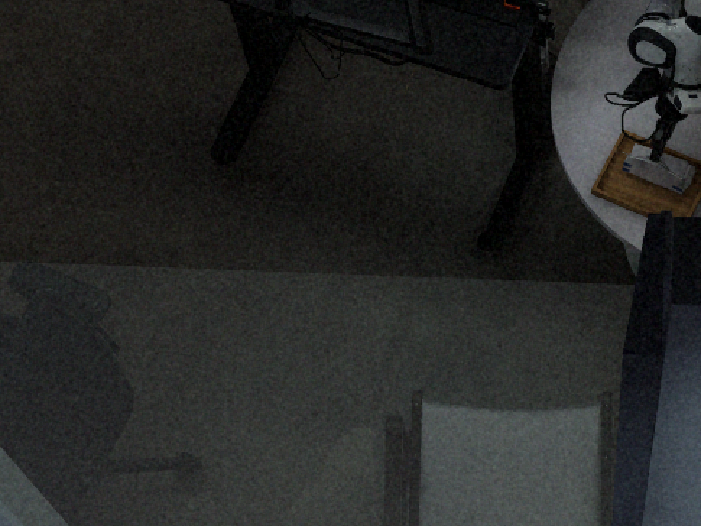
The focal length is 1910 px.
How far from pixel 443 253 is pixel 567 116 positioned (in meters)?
0.818

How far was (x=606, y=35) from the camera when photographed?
14.753ft

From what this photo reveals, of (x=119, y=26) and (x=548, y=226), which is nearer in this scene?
(x=548, y=226)

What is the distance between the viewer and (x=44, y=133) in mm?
5413

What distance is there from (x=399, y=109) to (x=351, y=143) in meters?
0.168

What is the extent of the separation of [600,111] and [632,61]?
154 millimetres

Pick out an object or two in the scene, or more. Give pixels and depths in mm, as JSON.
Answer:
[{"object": "white folded cloth", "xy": [669, 174], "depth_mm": 4272}, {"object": "wooden tray", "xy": [622, 179], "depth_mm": 4330}]

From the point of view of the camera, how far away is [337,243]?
5.176 m

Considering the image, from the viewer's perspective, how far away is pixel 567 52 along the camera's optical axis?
14.727 feet

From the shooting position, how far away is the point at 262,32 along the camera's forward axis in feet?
16.855

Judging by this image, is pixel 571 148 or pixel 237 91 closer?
pixel 571 148

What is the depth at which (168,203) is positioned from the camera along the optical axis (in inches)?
207.92

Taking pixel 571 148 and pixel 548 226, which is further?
pixel 548 226

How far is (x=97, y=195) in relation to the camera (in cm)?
531.4

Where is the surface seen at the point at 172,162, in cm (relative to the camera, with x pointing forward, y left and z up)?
(533.1, 49.4, 27.9)

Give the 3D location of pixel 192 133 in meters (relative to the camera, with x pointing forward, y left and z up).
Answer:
(5.362, 0.441, 0.362)

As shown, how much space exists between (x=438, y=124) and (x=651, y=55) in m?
1.300

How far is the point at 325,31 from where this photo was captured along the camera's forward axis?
429.1 cm
